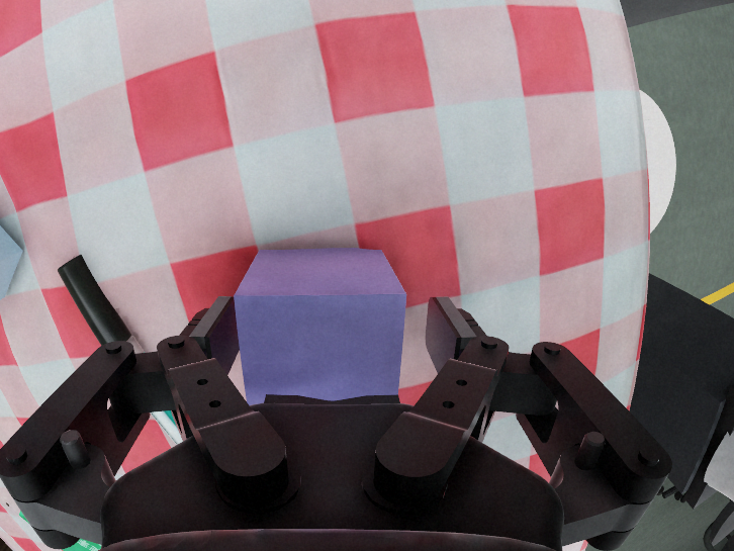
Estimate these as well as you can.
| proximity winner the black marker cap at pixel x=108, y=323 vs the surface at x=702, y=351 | black marker cap at pixel x=108, y=323 |
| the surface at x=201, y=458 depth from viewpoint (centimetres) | 6.4 |
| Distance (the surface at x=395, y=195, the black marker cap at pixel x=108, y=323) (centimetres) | 13.6 |
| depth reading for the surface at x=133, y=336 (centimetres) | 16.1 |
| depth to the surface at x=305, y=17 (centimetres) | 12.8 |
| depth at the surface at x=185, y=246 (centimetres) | 15.3 |
